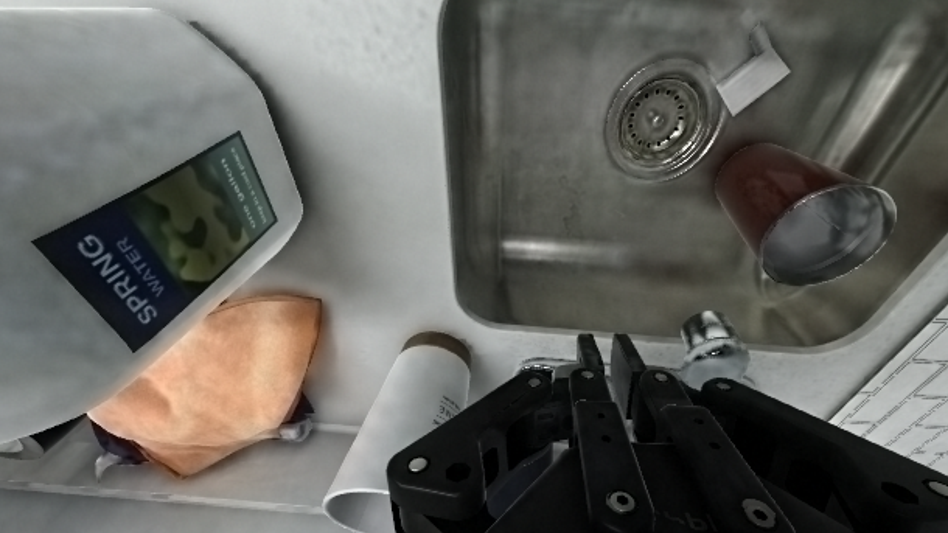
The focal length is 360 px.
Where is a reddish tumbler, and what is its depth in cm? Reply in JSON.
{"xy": [813, 243], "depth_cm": 32.9}
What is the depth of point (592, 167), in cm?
39.6
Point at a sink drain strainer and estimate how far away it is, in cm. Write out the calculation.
Location: (661, 114)
Endpoints: (634, 94), (686, 146)
Size in pixels = sqrt((686 - 634)^2 + (146 - 94)^2) = 74 px
Actual size ≈ 8.0 cm
Depth = focal length * actual size / size in pixels = 360 * 8.0 / 74 = 38.9 cm
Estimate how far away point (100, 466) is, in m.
0.399
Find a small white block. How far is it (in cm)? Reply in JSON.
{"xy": [768, 69], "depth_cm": 32.2}
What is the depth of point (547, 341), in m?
0.357
